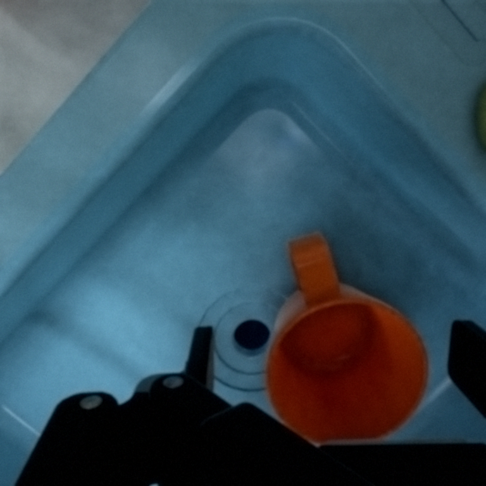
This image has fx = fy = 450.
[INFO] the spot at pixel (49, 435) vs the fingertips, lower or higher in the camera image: lower
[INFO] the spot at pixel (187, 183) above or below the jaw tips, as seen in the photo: above
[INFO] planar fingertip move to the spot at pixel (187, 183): left: 2.1 in; up: 2.1 in
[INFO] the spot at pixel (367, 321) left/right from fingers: right: 0.9 in
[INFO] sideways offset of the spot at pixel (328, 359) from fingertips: right: 0.3 in
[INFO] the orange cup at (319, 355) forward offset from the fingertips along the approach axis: 1.0 in
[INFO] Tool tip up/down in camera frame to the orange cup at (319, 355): down
